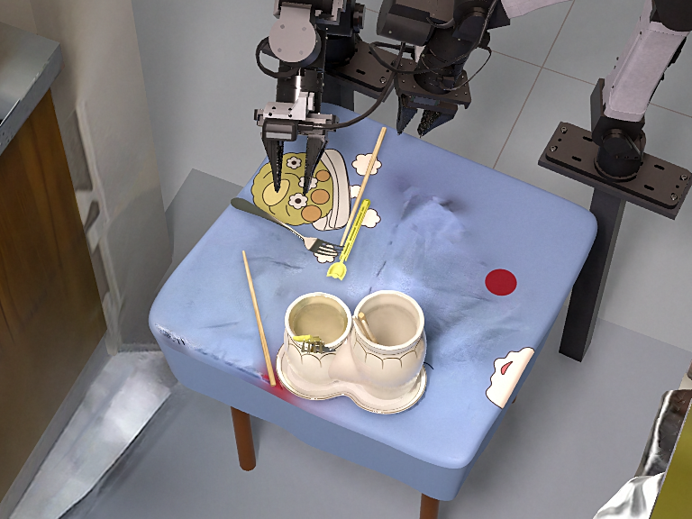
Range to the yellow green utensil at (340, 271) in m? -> about 2.05 m
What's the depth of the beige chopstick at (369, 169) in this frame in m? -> about 2.14 m
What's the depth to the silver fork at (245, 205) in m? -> about 2.11 m
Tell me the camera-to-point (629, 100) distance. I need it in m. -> about 1.97 m
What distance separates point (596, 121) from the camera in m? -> about 2.01 m
